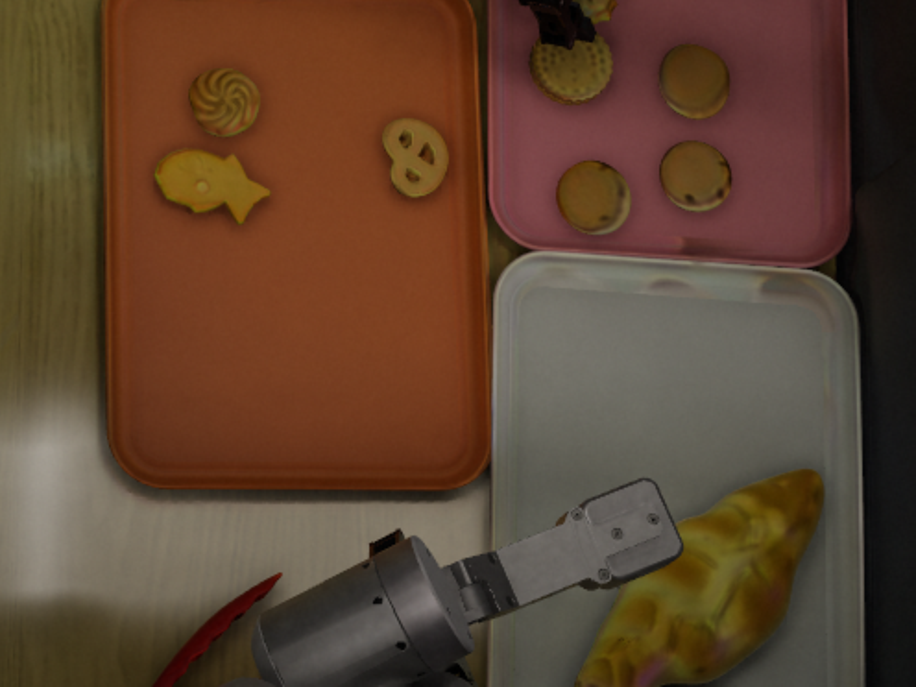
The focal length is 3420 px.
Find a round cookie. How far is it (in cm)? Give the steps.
Location: (601, 189)
Endpoints: (555, 197), (631, 197)
Span in the image = 631 − 555 = 76 px
Real span ≈ 4.4 cm
Depth = focal length × real span ÷ span in the image = 3420 × 4.4 ÷ 76 = 198.0 cm
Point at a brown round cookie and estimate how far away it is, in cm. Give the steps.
Location: (700, 87)
Endpoints: (693, 44), (693, 120)
Span in the image = 120 − 44 = 76 px
Real span ≈ 4.6 cm
Depth = focal length × real span ÷ span in the image = 3420 × 4.6 ÷ 76 = 207.0 cm
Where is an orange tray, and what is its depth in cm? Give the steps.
Location: (329, 305)
Endpoints: (103, 228), (487, 223)
Span in the image = √((487 − 103)² + (228 − 223)²) = 384 px
Real span ≈ 21.7 cm
Depth = focal length × real span ÷ span in the image = 3420 × 21.7 ÷ 384 = 193.3 cm
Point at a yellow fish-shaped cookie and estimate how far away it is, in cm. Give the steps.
Location: (213, 181)
Endpoints: (155, 168), (267, 197)
Span in the image = √((267 − 155)² + (197 − 168)²) = 116 px
Real span ≈ 6.5 cm
Depth = focal length × real span ÷ span in the image = 3420 × 6.5 ÷ 116 = 191.6 cm
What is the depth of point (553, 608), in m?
1.90
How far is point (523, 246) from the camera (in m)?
1.94
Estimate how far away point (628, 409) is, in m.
1.94
